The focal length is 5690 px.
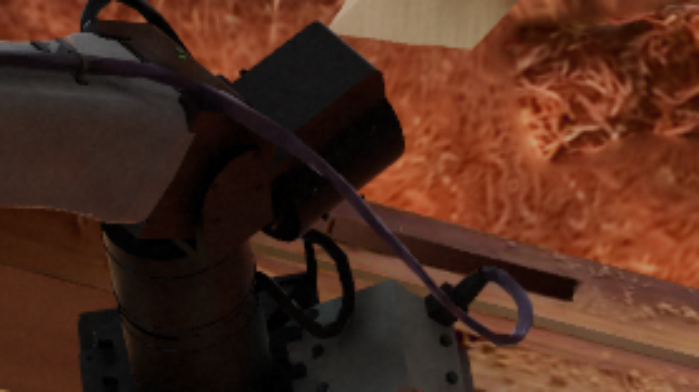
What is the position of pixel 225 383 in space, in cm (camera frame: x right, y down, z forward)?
(-5.0, 7.5, 228.8)

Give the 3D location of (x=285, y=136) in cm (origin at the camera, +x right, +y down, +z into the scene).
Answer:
(-2.4, -2.3, 217.3)

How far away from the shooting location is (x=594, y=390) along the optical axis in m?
2.547

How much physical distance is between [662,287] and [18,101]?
1.954ft

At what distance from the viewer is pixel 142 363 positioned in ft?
7.506

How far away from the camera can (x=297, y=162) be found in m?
2.255

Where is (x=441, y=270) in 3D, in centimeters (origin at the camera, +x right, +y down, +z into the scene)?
(4.2, 3.4, 259.1)

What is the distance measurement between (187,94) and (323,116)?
0.104 meters

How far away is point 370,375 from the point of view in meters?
2.302

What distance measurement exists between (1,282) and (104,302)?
49 millimetres

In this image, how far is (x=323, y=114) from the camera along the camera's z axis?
88.48 inches

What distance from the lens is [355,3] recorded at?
9.664 feet

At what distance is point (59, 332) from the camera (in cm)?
259.1

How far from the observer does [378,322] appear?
2316mm

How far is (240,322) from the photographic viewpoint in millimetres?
2271
